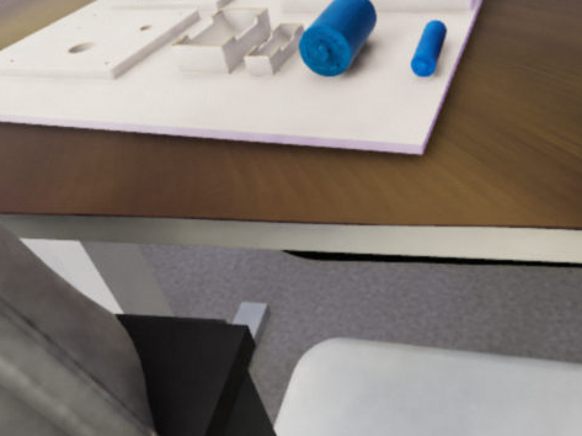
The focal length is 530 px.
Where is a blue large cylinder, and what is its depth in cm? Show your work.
Position in the image: (316, 46)
Edge pixels: (316, 18), (360, 47)
Apparent size = sqrt((360 - 316)^2 + (47 - 18)^2) = 53 px
Real size ≈ 3.1 cm
Distance = focal length * real size / apparent size = 530 * 3.1 / 53 = 31.0 cm
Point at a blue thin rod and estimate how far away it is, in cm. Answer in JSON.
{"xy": [418, 63], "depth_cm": 29.9}
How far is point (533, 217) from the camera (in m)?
0.21
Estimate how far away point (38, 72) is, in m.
0.38
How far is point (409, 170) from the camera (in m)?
0.24
